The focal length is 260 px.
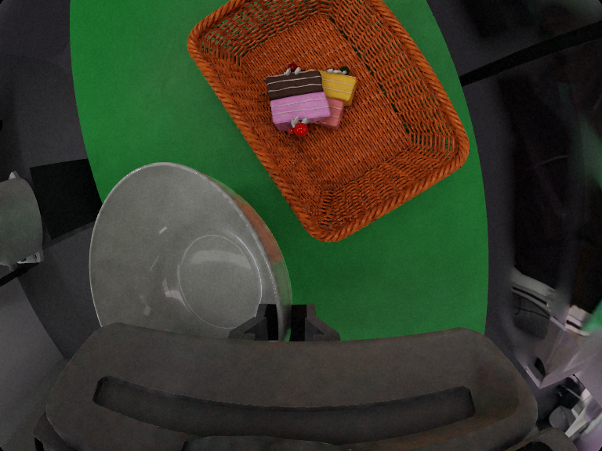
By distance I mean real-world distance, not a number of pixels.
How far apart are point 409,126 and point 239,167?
0.241 m

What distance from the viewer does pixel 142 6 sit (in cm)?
26.8

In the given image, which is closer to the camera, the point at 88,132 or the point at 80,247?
the point at 88,132

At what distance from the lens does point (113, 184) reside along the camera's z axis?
36.1cm

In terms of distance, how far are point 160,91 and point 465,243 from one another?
21.14 inches

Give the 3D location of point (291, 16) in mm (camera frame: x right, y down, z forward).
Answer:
(-13, -273, 260)

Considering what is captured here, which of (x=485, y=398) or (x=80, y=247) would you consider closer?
(x=485, y=398)

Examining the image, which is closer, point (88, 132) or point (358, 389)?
point (358, 389)

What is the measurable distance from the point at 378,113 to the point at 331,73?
8.1 cm

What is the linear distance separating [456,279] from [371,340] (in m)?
0.360

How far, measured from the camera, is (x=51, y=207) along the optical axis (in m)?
0.310

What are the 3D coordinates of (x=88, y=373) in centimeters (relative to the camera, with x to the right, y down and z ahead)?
(-8.8, 6.1, 6.8)

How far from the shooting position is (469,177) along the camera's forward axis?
32.9 centimetres

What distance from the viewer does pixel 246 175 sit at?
0.348m

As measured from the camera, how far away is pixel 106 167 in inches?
13.86

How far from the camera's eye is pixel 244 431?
0.062m

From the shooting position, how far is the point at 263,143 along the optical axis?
0.856ft
